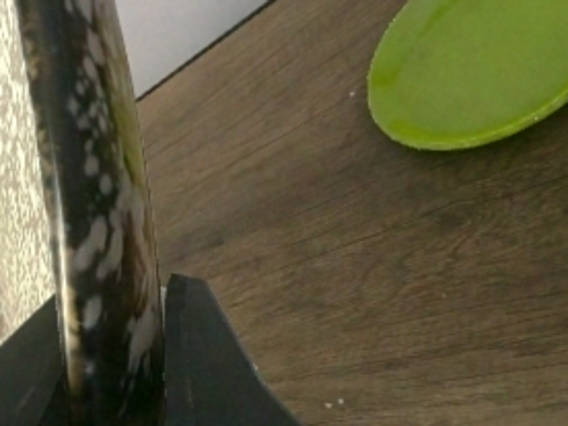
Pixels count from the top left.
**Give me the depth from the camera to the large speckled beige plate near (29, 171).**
About 0.147 m.

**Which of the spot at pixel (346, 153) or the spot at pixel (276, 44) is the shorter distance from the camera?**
The spot at pixel (346, 153) is closer.

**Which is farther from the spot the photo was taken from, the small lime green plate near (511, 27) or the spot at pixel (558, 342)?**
The small lime green plate near (511, 27).

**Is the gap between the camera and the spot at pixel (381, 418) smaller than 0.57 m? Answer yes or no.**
yes

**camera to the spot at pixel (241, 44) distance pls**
0.601 m.

